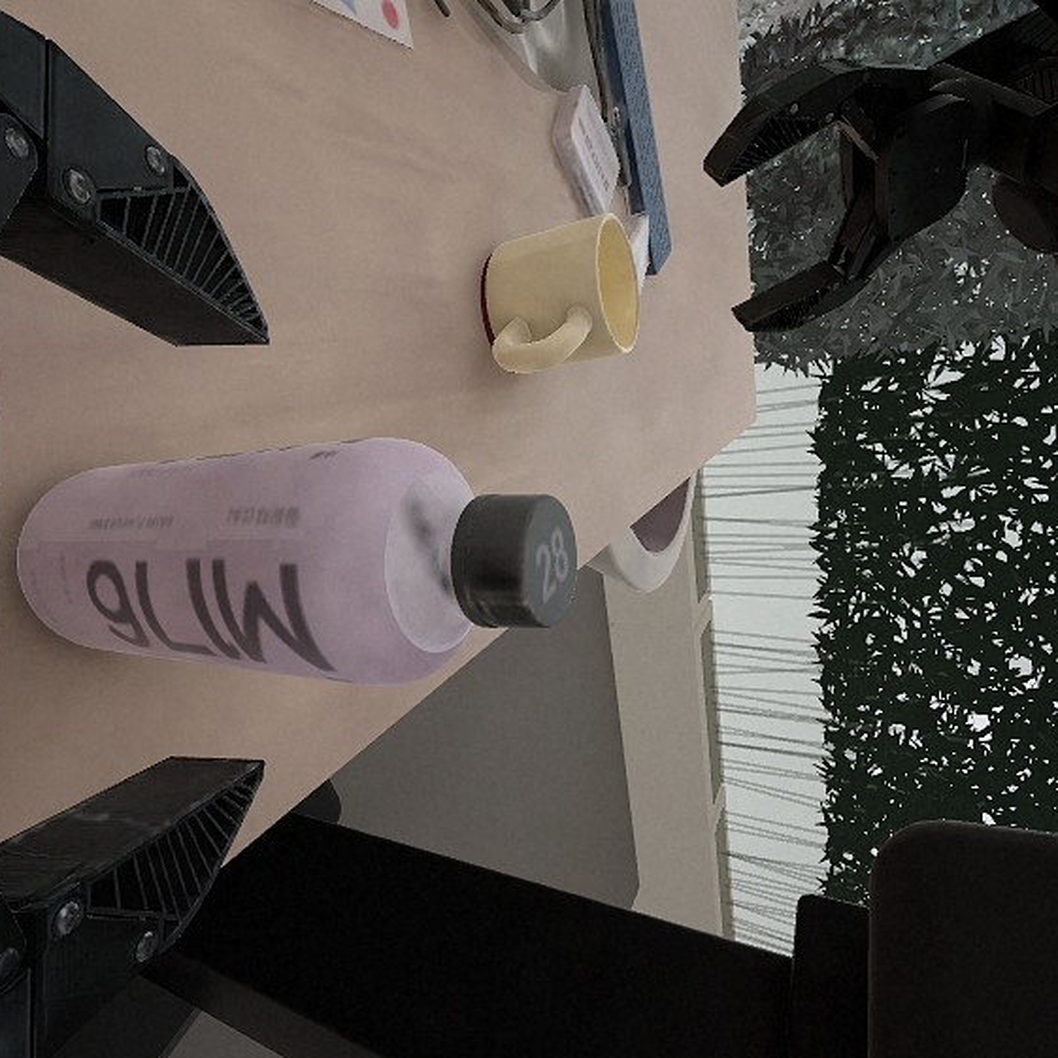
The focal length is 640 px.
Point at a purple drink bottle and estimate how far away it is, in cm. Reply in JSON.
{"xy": [219, 576], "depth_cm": 14.9}
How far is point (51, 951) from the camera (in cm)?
9.9
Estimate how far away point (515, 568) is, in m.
0.129
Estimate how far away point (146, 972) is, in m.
0.681
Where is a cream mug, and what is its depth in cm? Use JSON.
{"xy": [578, 295], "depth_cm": 41.9}
